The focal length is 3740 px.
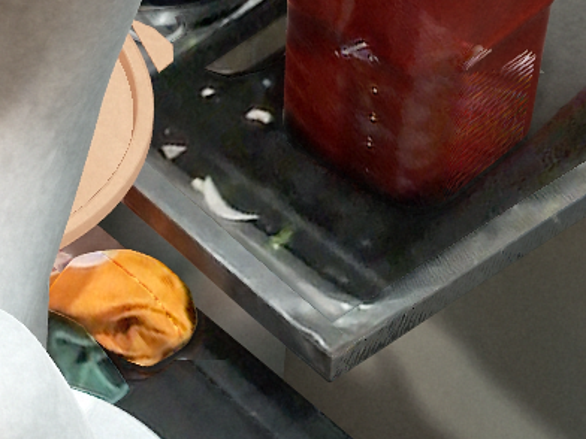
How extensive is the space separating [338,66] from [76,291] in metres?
0.24

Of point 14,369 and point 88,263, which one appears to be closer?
point 14,369

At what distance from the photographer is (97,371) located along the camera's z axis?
243.1 centimetres

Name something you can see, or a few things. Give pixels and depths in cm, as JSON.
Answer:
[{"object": "orange rag", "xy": [91, 285], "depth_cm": 245.9}]

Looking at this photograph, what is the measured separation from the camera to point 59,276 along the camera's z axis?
2.47 m

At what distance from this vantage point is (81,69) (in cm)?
169.0

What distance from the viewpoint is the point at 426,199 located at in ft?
7.87

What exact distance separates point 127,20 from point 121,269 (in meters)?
0.79

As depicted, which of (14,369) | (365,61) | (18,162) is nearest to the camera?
(14,369)

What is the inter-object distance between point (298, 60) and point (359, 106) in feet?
0.17

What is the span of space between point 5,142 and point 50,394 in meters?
0.37

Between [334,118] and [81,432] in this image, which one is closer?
[81,432]

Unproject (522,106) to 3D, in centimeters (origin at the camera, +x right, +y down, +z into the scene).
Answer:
(14.9, -7.3, 242.7)

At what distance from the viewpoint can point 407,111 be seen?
7.693 ft

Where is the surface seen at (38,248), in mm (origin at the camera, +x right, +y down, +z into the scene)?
(-118, 14, 1733)

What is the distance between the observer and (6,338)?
1341mm

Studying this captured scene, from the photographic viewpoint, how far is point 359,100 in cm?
236.9

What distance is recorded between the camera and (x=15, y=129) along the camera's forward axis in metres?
1.70
